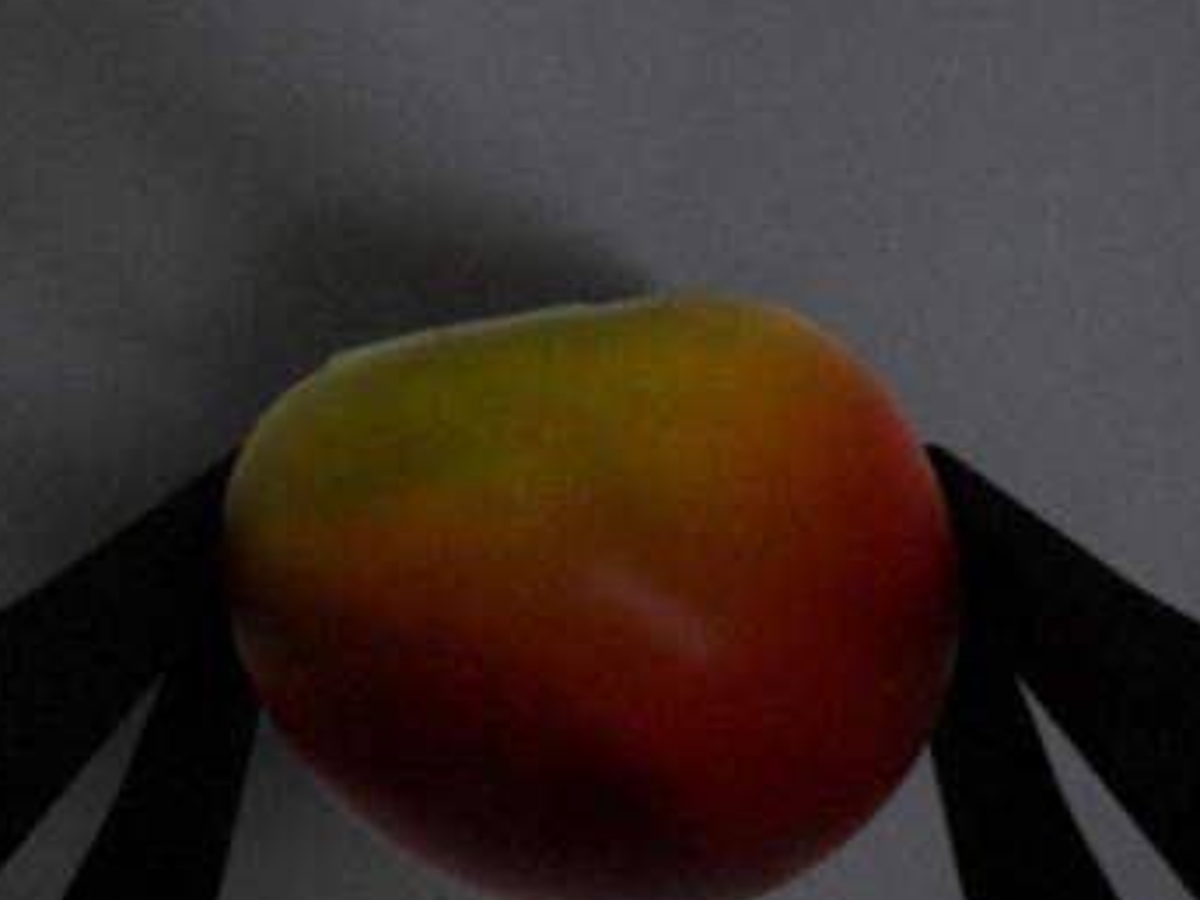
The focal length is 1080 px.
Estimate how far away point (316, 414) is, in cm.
8.6
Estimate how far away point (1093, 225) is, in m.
0.18
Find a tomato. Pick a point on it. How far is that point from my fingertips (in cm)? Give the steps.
Where the fingertips would meet: pixel (590, 488), depth ≈ 11.6 cm
Tomato: pixel (645, 726), depth ≈ 7.3 cm
Forward = object depth - fingertip depth = 7.3 - 11.6 = -4.3 cm
Right of the fingertips ≈ 0.4 cm
Down from the fingertips ≈ 0.9 cm
Straight-line distance = sqrt(forward^2 + right^2 + down^2) = sqrt((-4.3)^2 + 0.4^2 + 0.9^2) = 4.4 cm
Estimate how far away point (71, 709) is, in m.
0.07
